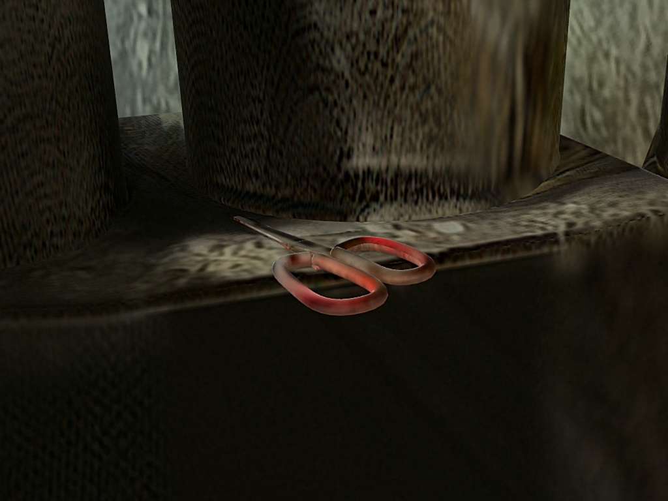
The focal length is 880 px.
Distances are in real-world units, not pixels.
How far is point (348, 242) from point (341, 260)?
22 mm

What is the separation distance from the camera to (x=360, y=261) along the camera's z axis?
595 millimetres

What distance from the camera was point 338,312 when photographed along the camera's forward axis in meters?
0.54

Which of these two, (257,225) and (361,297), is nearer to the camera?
(361,297)

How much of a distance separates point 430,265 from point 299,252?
0.09 m

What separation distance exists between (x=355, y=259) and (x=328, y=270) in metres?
0.02

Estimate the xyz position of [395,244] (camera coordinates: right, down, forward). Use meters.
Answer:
(0.044, -0.004, 0.620)

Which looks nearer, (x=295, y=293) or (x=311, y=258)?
(x=295, y=293)

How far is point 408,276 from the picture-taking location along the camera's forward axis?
0.57m

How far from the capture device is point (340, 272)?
0.59 metres

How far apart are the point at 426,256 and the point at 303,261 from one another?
0.279 ft

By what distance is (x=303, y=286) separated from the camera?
558 millimetres

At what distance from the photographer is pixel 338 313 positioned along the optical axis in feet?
1.76

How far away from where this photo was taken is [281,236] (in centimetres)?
65.3

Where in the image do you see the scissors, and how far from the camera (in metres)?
(372, 273), 0.583 metres

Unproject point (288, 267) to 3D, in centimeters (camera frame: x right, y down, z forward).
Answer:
(-3.1, 1.2, 60.5)

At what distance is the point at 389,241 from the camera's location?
24.58 inches

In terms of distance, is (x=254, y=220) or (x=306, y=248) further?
(x=254, y=220)
